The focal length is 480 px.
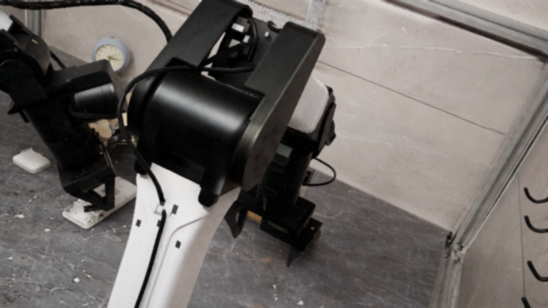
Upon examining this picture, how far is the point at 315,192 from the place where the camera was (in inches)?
39.78

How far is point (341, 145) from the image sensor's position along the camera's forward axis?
3.557ft

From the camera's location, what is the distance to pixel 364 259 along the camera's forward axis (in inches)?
34.03

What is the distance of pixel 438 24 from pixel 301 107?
0.561m

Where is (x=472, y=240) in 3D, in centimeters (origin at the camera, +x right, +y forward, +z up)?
(41.7, 101.1, -18.2)

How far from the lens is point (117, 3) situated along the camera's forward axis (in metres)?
0.622

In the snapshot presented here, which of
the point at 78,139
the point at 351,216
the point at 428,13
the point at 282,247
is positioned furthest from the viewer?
the point at 351,216

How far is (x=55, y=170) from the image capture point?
0.862m

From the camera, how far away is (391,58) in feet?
3.181

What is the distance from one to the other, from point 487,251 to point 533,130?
235 millimetres

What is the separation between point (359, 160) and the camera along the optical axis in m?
1.078

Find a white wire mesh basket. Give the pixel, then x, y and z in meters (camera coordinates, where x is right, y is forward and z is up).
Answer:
(255, 4), at (-0.038, 1.008, 0.313)

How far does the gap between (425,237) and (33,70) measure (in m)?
0.765

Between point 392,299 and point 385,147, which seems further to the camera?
point 385,147

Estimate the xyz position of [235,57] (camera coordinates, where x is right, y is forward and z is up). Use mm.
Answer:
(-29, 358, 72)

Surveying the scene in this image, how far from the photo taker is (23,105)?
581mm

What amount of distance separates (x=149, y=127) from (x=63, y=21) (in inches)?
44.92

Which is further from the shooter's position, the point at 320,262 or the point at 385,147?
the point at 385,147
